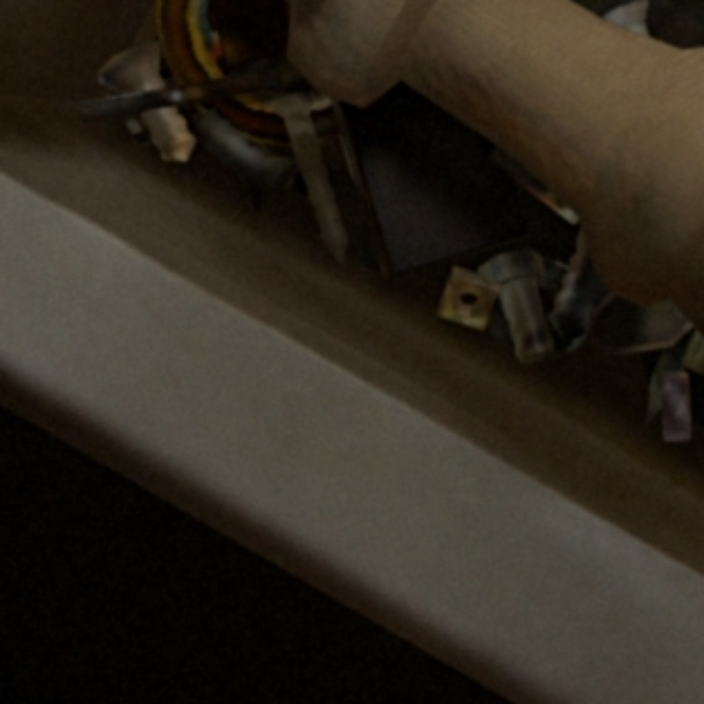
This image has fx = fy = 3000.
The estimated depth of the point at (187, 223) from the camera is 28 centimetres.
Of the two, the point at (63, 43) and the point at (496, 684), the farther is the point at (63, 43).
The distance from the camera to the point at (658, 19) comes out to 31 centimetres.
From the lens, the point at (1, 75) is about 30 centimetres away.
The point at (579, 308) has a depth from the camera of 31 centimetres.
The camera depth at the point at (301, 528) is 25 centimetres.
